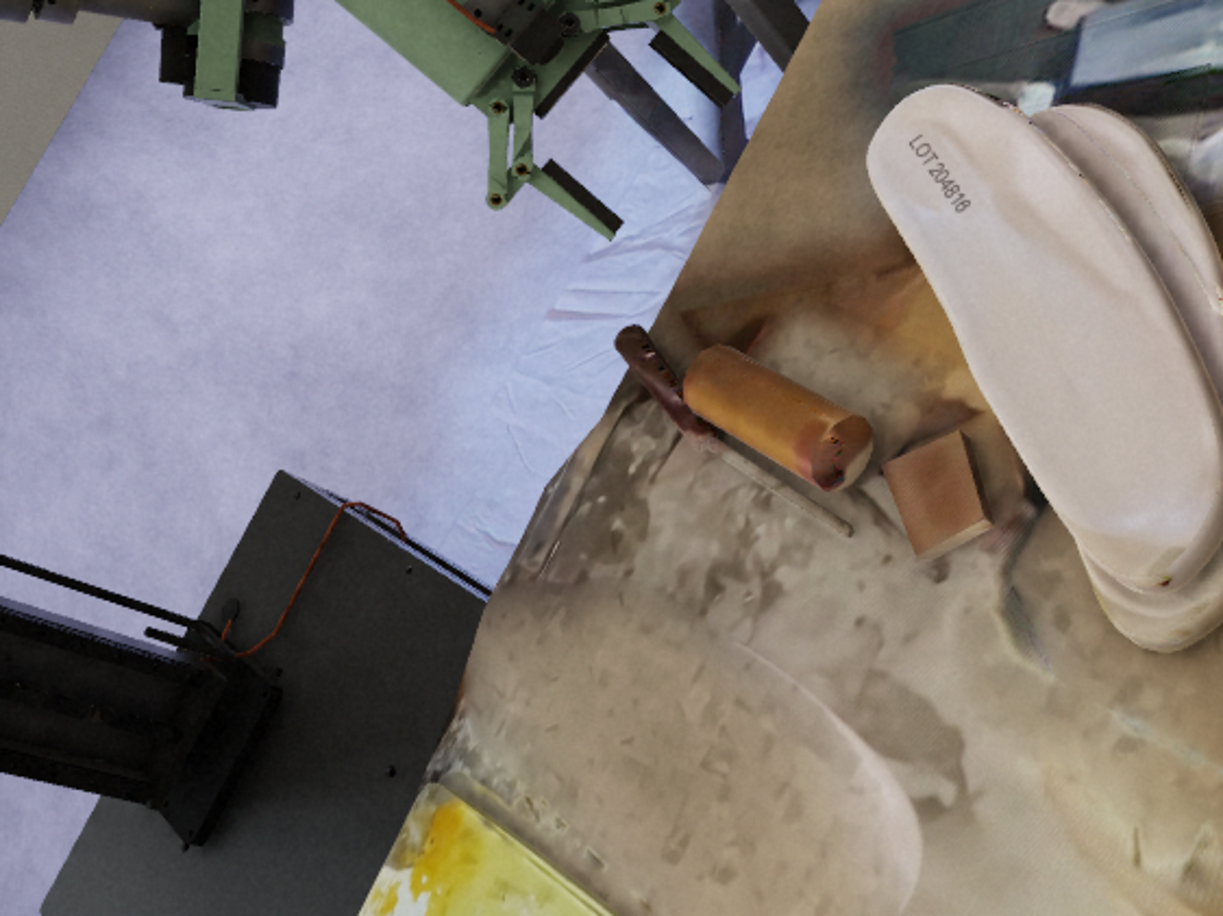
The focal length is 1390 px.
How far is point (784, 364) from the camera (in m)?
0.769
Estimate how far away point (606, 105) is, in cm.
209.8
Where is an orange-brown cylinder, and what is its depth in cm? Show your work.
Pixel: (777, 403)
Endpoints: (758, 452), (796, 381)
Span in the image = √((796 - 758)² + (452 - 381)²) = 81 px
Actual span ≈ 4.2 cm
Distance from the camera = focal length × actual span / span in the image = 1390 × 4.2 / 81 = 72.1 cm
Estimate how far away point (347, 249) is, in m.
2.386
